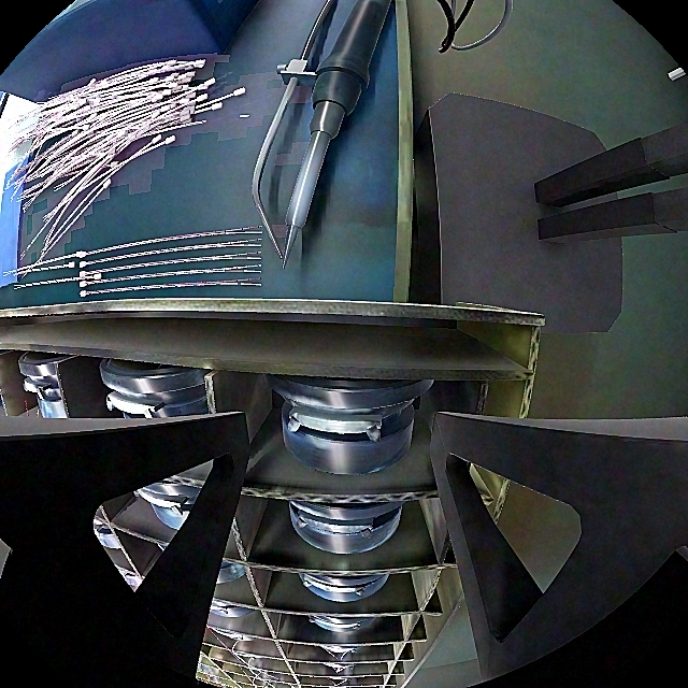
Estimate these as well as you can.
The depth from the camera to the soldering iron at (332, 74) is 9.1 cm.
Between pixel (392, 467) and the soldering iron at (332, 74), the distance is 15.6 cm.
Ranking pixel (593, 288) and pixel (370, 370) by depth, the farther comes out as pixel (593, 288).
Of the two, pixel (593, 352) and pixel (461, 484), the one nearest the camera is pixel (461, 484).
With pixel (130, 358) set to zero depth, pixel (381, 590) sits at 3.8 cm.
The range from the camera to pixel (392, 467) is 9.5 cm.
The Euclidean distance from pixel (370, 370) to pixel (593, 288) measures 86.7 cm.
